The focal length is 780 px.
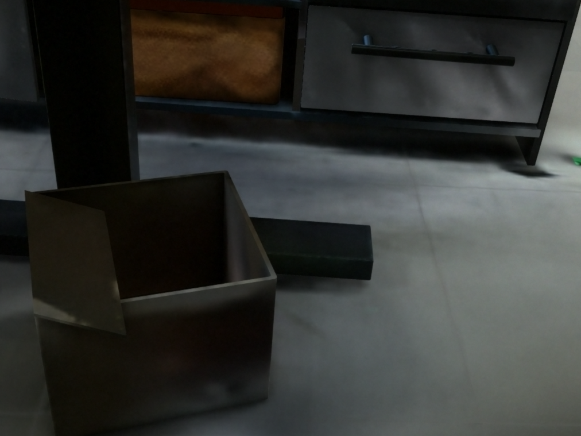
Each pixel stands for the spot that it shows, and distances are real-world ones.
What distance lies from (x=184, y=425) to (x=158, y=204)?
0.696 feet

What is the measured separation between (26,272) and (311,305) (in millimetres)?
310

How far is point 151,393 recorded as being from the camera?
66.6 cm

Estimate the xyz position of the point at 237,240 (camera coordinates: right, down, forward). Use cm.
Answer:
(-5.0, 2.1, 74.0)

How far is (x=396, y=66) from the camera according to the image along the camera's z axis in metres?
1.020

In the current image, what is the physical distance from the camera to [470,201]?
1014 millimetres

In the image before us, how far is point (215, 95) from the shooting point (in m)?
1.060

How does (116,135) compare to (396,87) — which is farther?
(396,87)

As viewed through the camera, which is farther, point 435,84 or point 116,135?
point 435,84

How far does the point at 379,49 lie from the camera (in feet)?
3.173

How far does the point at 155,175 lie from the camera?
101.6 centimetres

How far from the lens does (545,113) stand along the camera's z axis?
1.052 meters

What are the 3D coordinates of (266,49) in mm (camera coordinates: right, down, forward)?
(-32, -221, 1019)

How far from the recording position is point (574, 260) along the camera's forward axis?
923 mm

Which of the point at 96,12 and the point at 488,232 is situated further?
the point at 488,232

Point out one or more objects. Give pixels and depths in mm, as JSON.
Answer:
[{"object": "carton", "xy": [194, 328], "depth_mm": 638}]

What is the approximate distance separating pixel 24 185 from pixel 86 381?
0.421 meters

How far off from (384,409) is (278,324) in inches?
5.75
